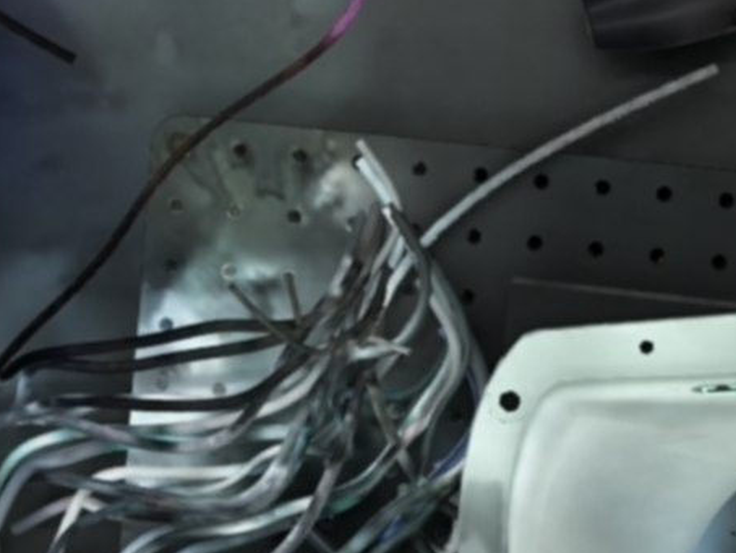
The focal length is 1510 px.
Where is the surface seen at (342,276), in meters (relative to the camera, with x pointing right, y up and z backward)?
(-0.010, 0.000, -0.625)

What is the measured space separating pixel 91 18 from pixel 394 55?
0.432 ft

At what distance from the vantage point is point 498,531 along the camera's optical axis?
589mm

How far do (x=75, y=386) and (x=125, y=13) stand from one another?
0.16 meters

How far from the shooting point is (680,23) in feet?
1.93

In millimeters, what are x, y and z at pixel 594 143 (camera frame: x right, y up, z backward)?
(95, 56, -632)

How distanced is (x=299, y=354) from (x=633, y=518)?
170 mm

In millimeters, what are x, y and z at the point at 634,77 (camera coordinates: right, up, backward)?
(111, 83, -628)

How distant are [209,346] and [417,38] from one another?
0.511 ft

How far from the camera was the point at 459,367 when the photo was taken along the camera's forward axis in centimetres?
61.1

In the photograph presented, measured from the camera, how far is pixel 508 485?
23.06 inches

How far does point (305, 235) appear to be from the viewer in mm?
636

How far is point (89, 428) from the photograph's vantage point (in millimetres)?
638

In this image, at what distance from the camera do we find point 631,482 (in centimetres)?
50.6

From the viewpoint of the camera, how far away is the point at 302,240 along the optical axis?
2.088 feet

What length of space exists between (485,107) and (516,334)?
10.7 cm

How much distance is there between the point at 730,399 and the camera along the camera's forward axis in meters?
0.52
